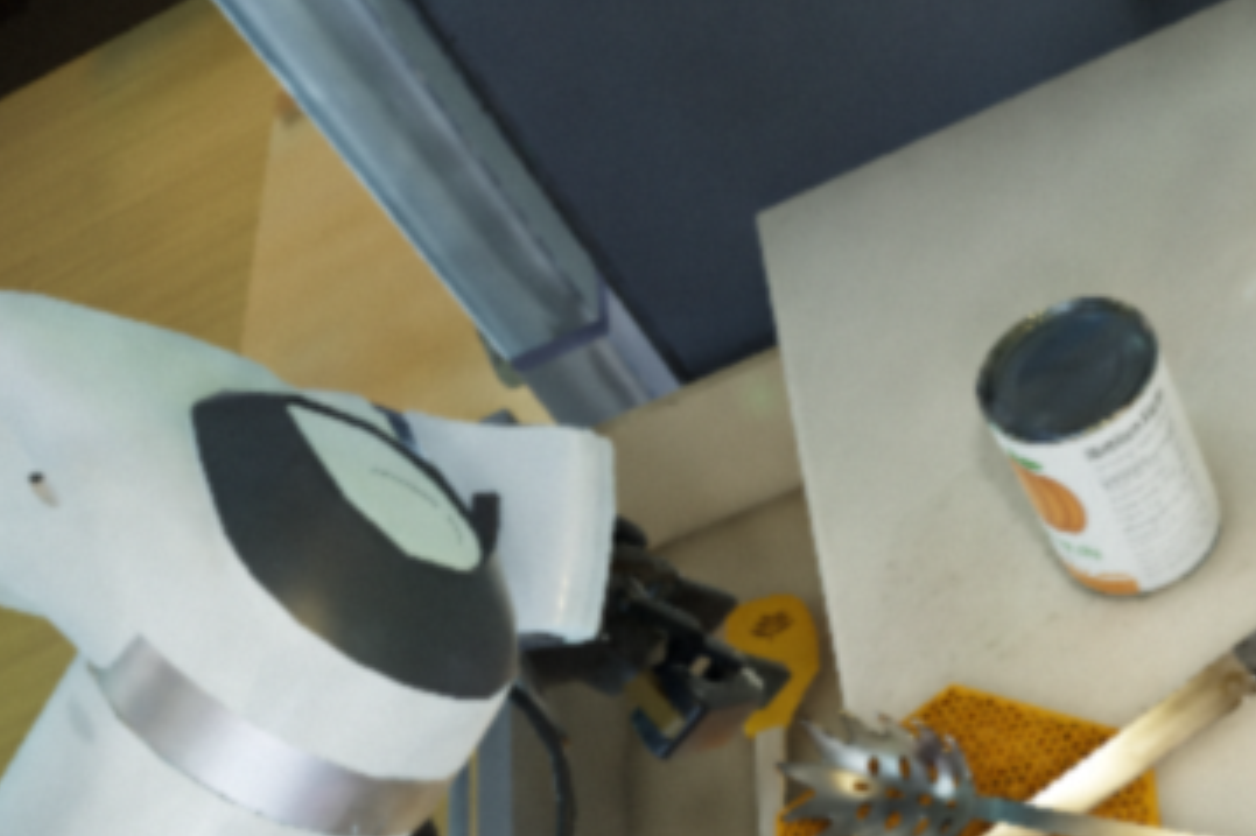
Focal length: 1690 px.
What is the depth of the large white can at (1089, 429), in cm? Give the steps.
Real span ≈ 13.3 cm
Edges: (1043, 308), (1153, 594)
Apparent span = √((1153 − 1043)² + (594 − 308)²) = 306 px
Distance = focal length × real span / apparent span = 1690 × 13.3 / 306 = 73.5 cm
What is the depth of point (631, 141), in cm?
97.3
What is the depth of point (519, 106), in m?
0.947
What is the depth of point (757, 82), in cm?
95.4
